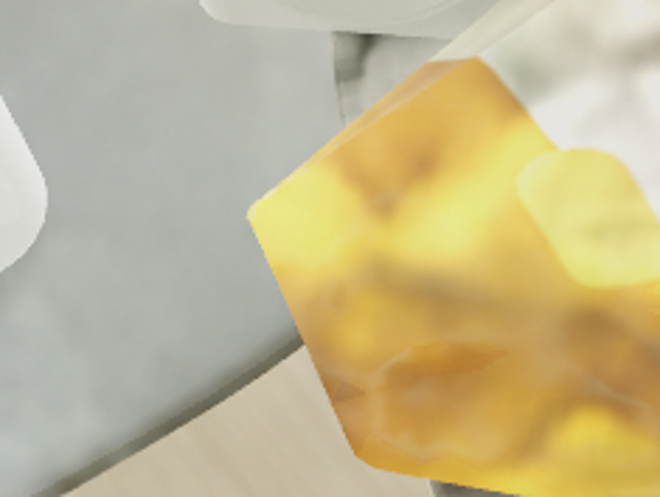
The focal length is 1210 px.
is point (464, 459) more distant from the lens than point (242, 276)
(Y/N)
N

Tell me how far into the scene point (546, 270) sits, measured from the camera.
Looks like 9.0 in.

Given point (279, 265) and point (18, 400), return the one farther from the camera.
Point (18, 400) is the more distant one.

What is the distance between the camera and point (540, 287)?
That's 9.0 in.

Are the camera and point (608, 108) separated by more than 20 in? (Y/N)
N

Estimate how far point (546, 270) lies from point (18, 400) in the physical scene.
Just about 15.4 in.

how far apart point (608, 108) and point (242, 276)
I get 14.3 in.

